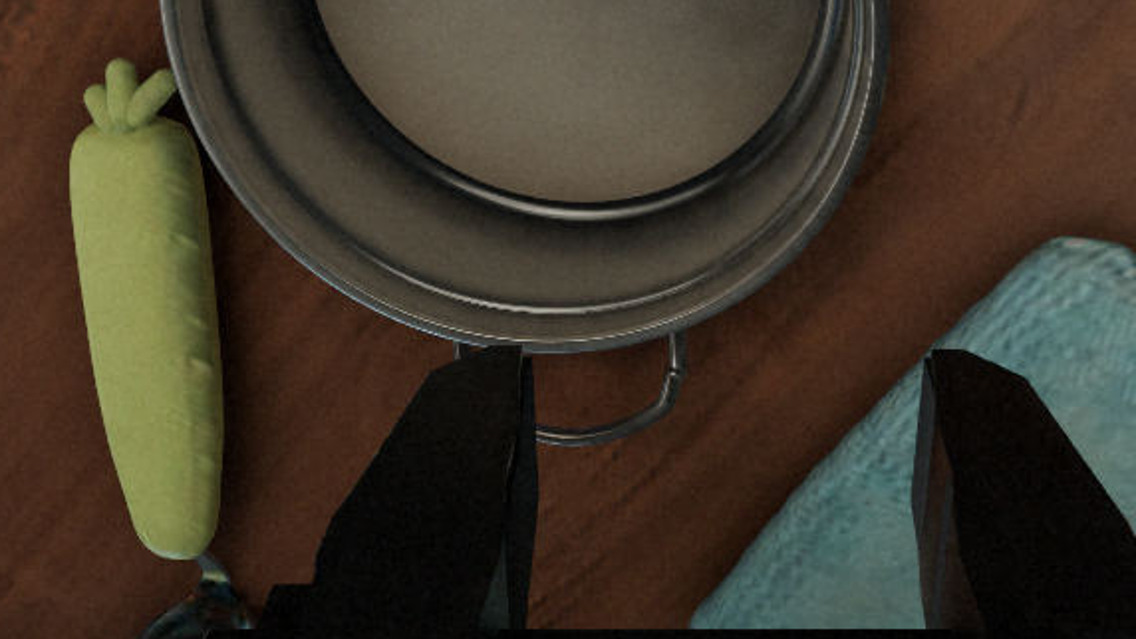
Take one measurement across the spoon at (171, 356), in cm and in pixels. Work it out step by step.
True size: about 2.1 cm
Opposite edges: (93, 366), (220, 351)
Size in the image = sqrt((220 - 93)^2 + (366 - 351)^2) = 128 px
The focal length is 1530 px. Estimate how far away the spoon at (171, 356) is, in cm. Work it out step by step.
Distance from the camera = focal length * true size / size in the image = 1530 * 2.1 / 128 = 25.1 cm
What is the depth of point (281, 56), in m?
0.234
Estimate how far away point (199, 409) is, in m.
0.260
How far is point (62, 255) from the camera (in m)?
0.265
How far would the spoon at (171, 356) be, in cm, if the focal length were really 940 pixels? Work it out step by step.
Distance from the camera = focal length * true size / size in the image = 940 * 2.1 / 128 = 15.4 cm
